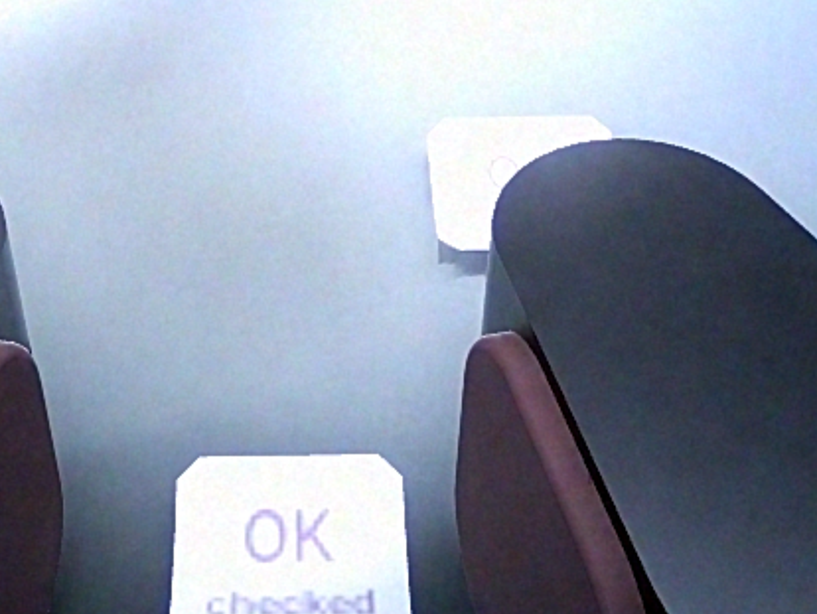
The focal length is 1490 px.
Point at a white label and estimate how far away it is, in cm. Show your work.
Pixel: (314, 549)
Opposite edges: (173, 561), (406, 558)
Span in the image = sqrt((406 - 173)**2 + (561 - 558)**2) = 233 px
True span ~ 2.1 cm
Distance = focal length * true span / span in the image = 1490 * 2.1 / 233 = 13.4 cm
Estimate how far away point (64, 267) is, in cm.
16.0
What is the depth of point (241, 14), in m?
0.191
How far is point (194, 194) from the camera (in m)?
0.168
